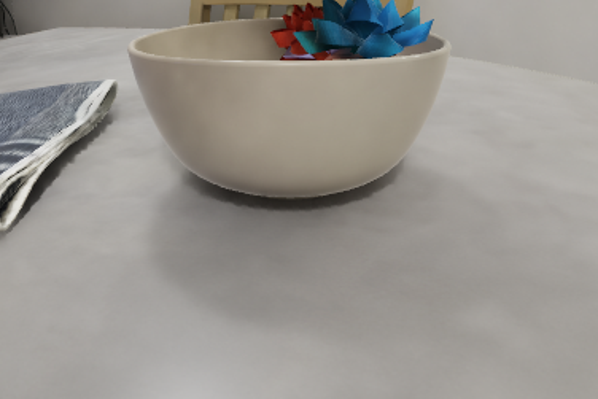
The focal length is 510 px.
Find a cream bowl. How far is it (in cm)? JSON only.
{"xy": [212, 104], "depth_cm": 18.2}
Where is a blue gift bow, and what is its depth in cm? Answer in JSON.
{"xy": [371, 26], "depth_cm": 20.9}
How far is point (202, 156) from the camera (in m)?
0.205
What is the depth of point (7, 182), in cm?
22.4
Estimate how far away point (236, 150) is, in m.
0.193
